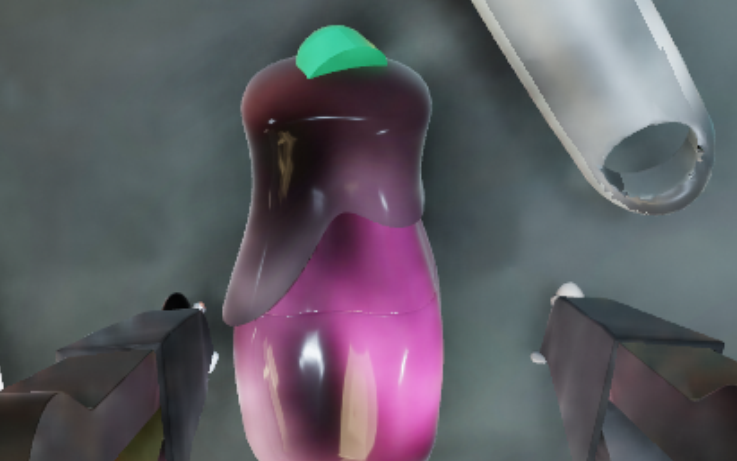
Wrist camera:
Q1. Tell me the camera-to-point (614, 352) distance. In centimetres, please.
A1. Approximately 16.0cm.

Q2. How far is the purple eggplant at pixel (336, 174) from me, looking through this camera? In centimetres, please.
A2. Approximately 17.2cm.

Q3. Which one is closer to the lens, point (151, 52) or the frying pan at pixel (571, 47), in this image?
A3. The frying pan at pixel (571, 47).

